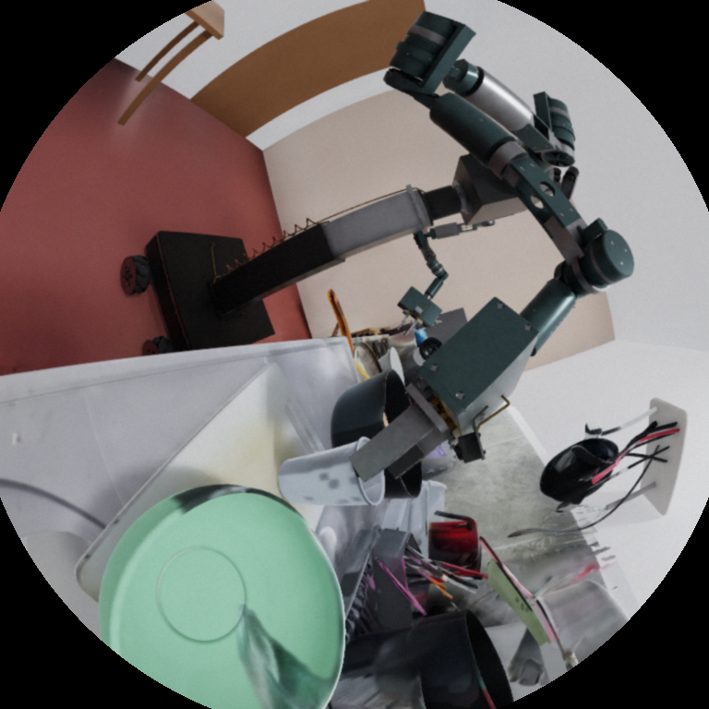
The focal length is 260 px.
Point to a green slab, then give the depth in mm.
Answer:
[501,581], 187 mm

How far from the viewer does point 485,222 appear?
1001 mm

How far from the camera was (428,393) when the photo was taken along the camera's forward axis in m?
0.172

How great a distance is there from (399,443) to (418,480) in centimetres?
29.6

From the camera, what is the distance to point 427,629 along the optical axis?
0.167 meters

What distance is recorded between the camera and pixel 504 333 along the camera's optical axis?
159 mm

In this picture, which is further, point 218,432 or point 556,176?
point 556,176

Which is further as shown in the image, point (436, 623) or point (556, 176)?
point (556, 176)

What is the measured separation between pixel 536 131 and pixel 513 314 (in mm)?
397

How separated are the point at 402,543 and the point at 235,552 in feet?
0.894

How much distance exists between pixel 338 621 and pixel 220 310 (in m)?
1.074

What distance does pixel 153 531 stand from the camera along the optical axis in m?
0.062

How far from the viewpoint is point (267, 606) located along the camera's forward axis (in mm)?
139

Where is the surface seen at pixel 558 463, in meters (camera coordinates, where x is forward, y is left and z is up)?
(0.343, -0.366, -0.196)

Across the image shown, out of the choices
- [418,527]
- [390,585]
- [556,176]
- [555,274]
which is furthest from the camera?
[556,176]

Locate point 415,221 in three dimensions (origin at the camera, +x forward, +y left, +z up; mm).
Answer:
(718, -187, 407)

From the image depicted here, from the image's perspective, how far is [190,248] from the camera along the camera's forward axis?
87.9 cm

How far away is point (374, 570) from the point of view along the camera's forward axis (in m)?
0.306
